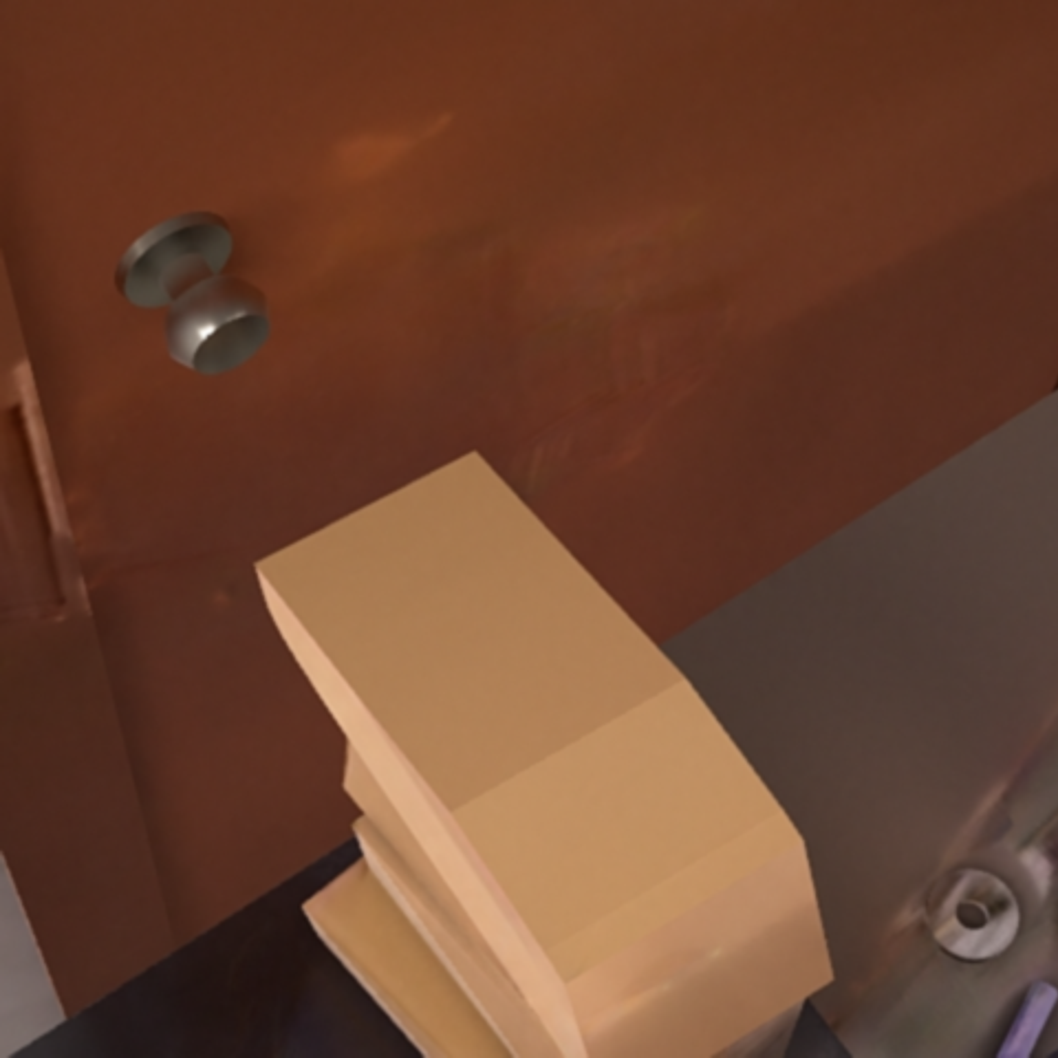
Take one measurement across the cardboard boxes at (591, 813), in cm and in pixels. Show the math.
Real size ≈ 27.8 cm
Edge pixels: (377, 500), (744, 1035)
Size in the image = √((744 - 377)² + (1035 - 500)²) = 649 px
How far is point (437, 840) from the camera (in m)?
1.06
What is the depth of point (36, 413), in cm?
123.7
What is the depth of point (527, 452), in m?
1.62
